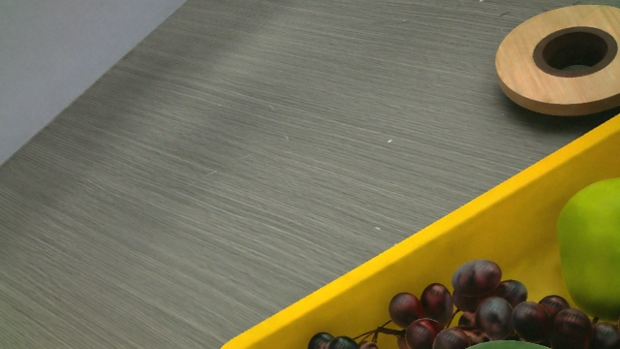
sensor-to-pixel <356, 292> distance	43.5cm
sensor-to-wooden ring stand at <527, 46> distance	58.8cm
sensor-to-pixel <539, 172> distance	44.7cm
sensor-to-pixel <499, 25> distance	66.1cm
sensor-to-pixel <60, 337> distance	56.2cm
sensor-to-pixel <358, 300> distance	43.9cm
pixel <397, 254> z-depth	43.6cm
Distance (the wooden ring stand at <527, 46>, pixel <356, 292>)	27.4cm
